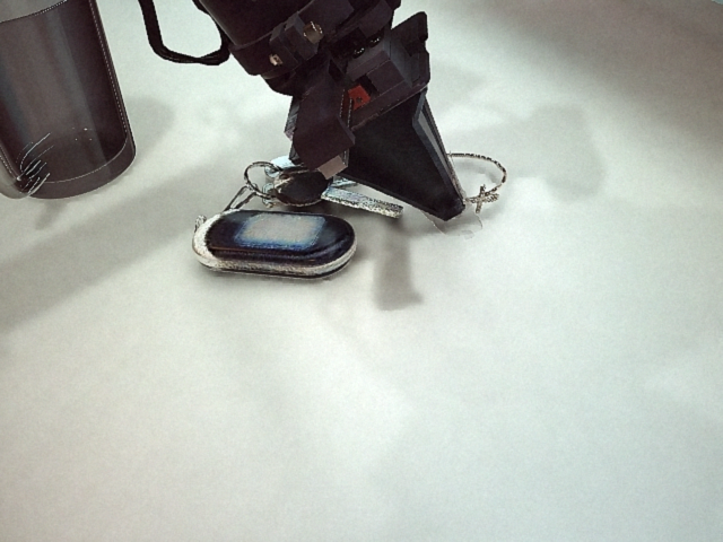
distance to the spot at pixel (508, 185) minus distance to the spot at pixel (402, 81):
97 mm
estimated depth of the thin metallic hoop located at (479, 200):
372 mm
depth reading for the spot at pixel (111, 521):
280 mm
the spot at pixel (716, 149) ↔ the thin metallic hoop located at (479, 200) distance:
118 mm
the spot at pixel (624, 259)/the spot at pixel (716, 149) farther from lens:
The spot at pixel (716, 149)
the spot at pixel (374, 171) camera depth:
359 mm
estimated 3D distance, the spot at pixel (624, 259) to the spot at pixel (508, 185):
73 mm
